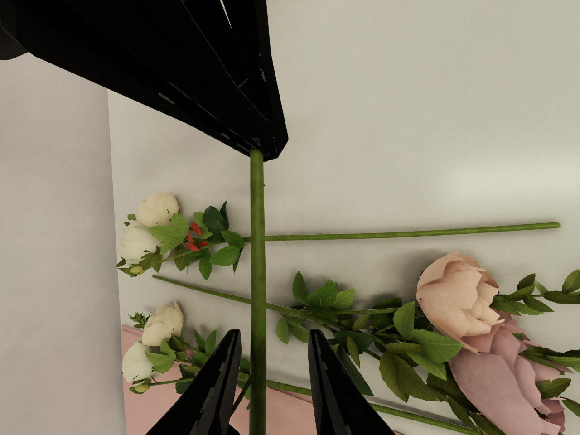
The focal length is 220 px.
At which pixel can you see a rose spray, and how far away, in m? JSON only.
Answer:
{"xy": [256, 292], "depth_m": 0.088}

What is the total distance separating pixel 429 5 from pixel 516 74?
0.094 m

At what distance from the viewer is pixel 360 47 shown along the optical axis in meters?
0.219

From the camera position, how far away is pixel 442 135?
192mm

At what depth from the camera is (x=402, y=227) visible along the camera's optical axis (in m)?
0.209

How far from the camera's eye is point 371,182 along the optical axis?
0.220 m

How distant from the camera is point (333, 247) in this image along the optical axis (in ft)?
0.789

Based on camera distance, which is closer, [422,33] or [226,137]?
[226,137]

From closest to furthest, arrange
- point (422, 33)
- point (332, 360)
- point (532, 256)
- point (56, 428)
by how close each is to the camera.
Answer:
point (332, 360) → point (532, 256) → point (422, 33) → point (56, 428)

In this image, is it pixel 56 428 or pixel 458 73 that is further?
pixel 56 428

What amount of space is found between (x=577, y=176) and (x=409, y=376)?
0.189 meters

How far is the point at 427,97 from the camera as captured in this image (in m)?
0.196

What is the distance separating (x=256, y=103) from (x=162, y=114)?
0.354m

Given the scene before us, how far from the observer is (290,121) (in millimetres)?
257

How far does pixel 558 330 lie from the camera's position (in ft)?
0.542

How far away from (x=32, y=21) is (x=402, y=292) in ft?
0.854

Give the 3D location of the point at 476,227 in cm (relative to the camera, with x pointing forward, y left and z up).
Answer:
(18.4, -15.6, -0.8)

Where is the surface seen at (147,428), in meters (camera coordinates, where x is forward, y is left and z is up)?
(0.409, 0.264, -0.392)
